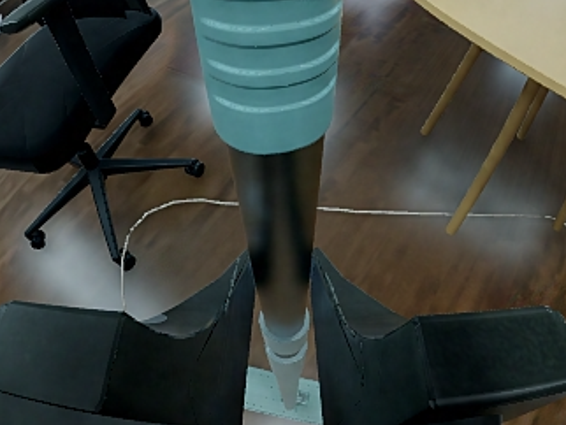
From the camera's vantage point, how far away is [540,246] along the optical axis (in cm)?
108.8

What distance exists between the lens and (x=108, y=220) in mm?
1113

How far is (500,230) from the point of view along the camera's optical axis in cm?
113.2

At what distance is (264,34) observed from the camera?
0.164ft

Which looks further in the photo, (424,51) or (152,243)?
(424,51)

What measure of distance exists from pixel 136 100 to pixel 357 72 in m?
0.972

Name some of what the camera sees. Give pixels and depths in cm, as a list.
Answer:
- black office chair [81,2]: 92.8 cm

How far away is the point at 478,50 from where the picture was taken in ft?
3.162

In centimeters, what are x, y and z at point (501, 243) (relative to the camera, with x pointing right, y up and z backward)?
(70.0, -9.7, -110.8)

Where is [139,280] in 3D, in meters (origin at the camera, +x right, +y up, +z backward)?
(-0.438, -0.205, -1.121)

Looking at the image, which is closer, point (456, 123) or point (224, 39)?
point (224, 39)

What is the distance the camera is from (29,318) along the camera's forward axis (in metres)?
0.037

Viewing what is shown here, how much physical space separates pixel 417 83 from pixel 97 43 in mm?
1253

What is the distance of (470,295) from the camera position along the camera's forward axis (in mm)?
1026

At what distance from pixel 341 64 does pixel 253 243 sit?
167.7cm

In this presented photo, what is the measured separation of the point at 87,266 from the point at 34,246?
0.239 m

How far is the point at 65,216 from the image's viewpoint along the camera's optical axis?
4.158ft

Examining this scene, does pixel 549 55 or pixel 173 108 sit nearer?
pixel 549 55
